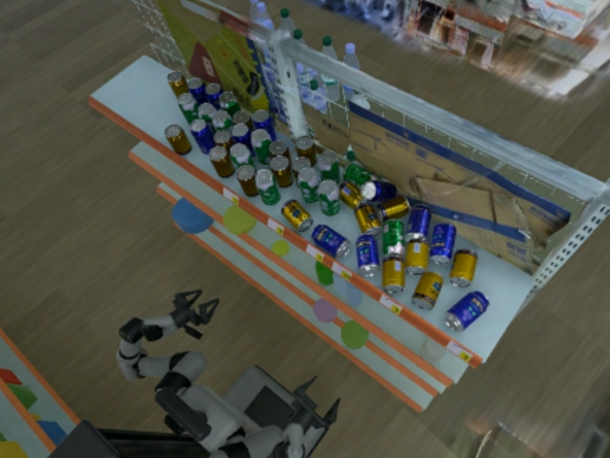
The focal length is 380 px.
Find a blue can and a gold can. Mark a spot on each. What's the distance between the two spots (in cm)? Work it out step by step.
Blue can: at (329, 244), depth ~ 110.6 cm
Gold can: at (291, 206), depth ~ 116.4 cm
Offset in the image plane ~ 17.0 cm
Depth offset = 116.4 - 110.6 = 5.8 cm
Distance = sqrt(offset in the image plane**2 + depth offset**2) = sqrt(17.0**2 + 5.8**2) = 18.0 cm
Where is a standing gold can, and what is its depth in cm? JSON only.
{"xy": [173, 133], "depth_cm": 129.9}
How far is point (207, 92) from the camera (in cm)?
134.0
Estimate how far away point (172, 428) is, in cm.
96.4
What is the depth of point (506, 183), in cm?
86.0
